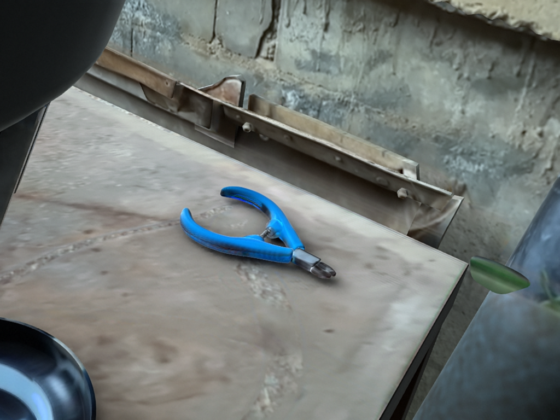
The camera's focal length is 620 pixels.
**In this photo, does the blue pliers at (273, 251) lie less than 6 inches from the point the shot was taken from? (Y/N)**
N

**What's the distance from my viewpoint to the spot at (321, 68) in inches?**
~38.1 inches

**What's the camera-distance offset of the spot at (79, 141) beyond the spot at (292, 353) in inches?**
~5.3 inches

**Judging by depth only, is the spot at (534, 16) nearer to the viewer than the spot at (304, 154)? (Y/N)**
Y

